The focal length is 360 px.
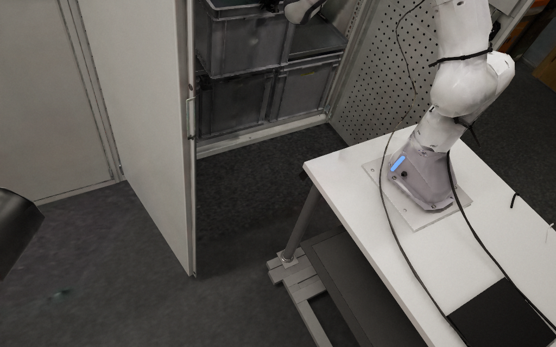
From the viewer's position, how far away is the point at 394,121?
1807 mm

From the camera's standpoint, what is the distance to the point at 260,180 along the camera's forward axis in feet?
6.437

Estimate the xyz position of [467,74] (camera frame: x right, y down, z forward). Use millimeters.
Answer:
(403, -211, 767)

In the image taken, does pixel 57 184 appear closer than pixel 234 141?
Yes

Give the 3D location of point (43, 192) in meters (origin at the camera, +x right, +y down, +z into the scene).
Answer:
(-1.046, 0.086, 1.608)

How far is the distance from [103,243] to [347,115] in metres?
1.450

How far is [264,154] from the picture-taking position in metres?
2.080

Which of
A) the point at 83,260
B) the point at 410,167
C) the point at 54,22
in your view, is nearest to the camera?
the point at 410,167

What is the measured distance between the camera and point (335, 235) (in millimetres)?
1434

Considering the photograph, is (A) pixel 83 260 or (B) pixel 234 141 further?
(B) pixel 234 141

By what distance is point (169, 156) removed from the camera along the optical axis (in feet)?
3.285

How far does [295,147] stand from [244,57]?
0.743m

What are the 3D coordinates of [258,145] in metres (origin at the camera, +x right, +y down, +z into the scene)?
(-0.113, -0.164, 2.114)

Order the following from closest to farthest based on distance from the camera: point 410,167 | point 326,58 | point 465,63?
point 465,63 < point 410,167 < point 326,58

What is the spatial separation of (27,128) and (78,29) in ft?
1.462

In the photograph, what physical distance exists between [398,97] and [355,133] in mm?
401

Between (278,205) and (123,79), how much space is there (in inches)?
41.12

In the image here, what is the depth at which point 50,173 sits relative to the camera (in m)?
1.544

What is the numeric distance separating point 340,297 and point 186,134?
81.4 cm

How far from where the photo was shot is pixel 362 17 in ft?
5.886

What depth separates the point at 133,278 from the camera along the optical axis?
5.015 ft

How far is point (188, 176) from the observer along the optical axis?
3.221 feet

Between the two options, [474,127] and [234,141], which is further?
[474,127]
